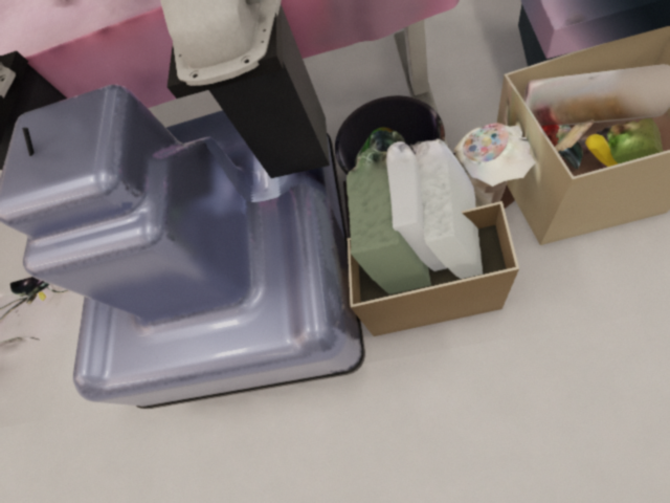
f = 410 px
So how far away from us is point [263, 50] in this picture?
0.569 m

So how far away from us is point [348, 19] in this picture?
0.784 m

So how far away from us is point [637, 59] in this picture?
0.997 m

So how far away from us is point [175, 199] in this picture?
0.649 m

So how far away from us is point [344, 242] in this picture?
1.070 m

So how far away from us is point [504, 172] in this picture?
0.937 m

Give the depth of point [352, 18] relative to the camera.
0.783 m

